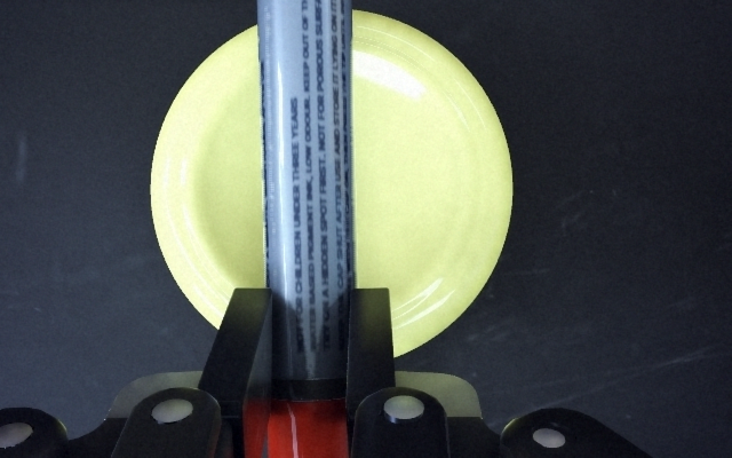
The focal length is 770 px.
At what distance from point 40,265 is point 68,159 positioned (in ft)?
0.121

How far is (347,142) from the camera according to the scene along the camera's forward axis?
0.144 meters

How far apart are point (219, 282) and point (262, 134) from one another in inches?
1.75

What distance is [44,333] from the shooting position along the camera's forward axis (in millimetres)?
259

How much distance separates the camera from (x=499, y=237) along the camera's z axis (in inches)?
7.04

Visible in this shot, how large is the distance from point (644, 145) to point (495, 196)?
0.363 ft

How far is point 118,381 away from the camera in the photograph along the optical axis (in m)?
0.258

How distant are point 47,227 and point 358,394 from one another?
18.9cm

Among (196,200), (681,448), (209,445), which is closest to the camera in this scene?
(209,445)

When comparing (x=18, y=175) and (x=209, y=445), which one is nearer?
(x=209, y=445)

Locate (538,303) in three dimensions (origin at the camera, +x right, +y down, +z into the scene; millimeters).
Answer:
(58, 25, 260)

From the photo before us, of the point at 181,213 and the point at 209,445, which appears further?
the point at 181,213

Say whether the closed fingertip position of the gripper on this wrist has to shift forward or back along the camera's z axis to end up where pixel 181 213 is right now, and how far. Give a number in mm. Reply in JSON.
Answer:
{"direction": "forward", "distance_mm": 30}

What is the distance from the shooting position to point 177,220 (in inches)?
6.93

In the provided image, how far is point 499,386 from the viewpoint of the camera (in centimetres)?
25.8

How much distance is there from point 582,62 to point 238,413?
0.202m

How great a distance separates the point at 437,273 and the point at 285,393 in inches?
2.01

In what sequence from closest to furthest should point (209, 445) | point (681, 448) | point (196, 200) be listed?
point (209, 445) → point (196, 200) → point (681, 448)

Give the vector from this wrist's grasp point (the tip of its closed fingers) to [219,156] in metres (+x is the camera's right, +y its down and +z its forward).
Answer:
(-0.024, -0.038, 0.032)

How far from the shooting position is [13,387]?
258mm

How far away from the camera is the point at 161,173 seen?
178 millimetres

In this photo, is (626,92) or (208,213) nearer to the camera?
(208,213)

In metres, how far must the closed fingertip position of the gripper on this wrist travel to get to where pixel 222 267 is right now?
0.038

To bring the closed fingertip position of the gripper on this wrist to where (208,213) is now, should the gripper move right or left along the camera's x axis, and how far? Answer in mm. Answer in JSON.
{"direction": "left", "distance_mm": 26}

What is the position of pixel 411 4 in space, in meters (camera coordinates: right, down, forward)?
(0.016, -0.078, 0.268)

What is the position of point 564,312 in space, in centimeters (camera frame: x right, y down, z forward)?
(6.7, 2.8, 26.0)

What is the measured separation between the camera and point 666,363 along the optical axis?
258mm
